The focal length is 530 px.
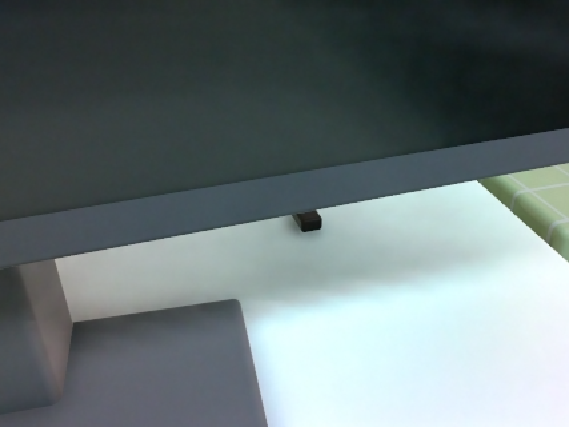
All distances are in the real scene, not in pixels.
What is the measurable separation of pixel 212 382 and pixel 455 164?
0.440 feet

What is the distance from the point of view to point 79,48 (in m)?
0.124

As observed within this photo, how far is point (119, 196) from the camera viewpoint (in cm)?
14.7

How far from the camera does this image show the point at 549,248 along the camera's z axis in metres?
0.326

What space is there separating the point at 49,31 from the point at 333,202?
0.092m

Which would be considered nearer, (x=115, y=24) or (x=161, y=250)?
(x=115, y=24)

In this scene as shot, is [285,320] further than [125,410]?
Yes

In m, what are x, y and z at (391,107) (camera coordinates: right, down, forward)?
(0.032, -0.032, 0.158)

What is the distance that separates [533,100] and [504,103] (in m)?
0.012

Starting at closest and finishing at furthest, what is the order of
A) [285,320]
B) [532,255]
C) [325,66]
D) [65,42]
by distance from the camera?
[65,42]
[325,66]
[285,320]
[532,255]

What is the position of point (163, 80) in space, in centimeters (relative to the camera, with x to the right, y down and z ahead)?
(-3.0, -3.3, 13.4)

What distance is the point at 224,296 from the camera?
28.9 cm

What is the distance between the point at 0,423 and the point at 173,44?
169mm

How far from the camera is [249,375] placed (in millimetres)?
231

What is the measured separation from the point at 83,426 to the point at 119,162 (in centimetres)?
12.3

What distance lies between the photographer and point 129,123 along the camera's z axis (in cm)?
13.7

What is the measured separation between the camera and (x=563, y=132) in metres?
0.185

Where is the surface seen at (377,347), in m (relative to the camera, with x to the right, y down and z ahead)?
(0.045, 0.065, 0.258)

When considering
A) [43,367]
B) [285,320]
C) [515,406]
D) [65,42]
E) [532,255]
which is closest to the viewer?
[65,42]

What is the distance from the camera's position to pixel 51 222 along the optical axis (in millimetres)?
145

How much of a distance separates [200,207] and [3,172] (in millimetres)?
51

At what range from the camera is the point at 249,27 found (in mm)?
133

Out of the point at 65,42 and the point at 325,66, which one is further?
the point at 325,66
